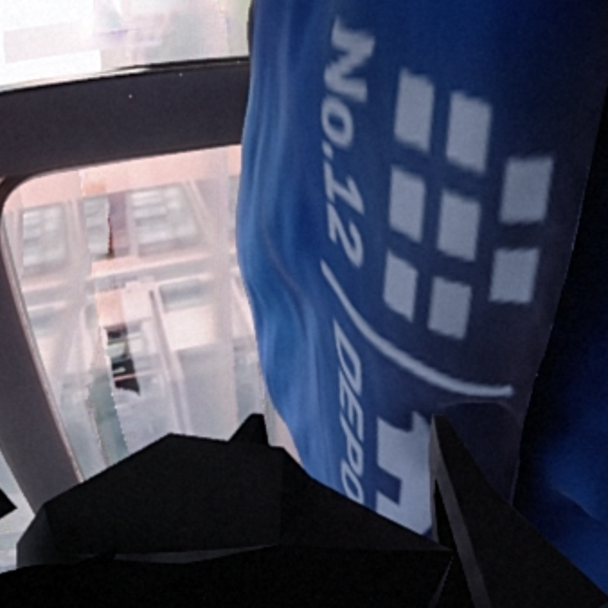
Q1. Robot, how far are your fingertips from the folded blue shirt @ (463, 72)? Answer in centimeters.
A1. 10.0 cm

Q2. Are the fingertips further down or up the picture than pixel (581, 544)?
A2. Up

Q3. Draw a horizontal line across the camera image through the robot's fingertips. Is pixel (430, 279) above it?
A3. Yes

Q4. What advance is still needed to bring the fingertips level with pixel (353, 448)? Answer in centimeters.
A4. 7.7 cm

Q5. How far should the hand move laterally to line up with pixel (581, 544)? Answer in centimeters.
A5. Right 9.3 cm

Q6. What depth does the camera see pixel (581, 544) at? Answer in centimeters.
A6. 22.0 cm

